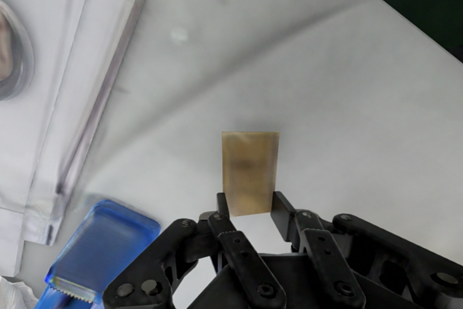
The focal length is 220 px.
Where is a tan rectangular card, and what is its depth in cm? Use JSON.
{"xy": [252, 182], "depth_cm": 16.0}
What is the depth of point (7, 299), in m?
0.243
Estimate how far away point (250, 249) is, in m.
0.088
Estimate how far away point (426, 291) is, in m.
0.075
